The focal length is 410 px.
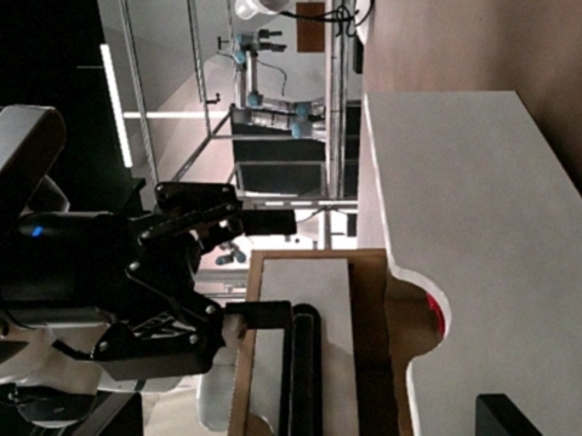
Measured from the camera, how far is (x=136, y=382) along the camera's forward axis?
79.9 cm

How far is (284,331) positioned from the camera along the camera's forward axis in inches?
13.56

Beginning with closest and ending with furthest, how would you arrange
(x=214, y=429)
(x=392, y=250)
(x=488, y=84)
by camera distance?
(x=392, y=250) → (x=488, y=84) → (x=214, y=429)

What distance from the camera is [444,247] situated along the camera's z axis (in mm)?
176

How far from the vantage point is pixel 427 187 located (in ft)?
0.664

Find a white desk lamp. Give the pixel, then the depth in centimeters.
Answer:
(360, 9), 101.7 centimeters

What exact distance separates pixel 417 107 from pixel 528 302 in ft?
0.456

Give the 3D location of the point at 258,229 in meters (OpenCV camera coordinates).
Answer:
(-0.022, 0.008, 0.299)

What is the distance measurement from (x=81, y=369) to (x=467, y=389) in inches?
27.22

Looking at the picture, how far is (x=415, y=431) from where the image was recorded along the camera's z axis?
13.3 cm

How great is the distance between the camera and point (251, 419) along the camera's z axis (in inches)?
12.71

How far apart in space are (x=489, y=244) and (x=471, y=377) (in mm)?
63

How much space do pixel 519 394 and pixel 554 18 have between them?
0.224 meters

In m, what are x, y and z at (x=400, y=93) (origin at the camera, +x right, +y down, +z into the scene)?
(0.071, -0.080, 0.262)

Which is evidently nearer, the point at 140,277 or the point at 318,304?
the point at 140,277

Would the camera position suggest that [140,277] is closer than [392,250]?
No

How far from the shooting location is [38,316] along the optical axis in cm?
25.6

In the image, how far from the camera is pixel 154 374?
0.235 m
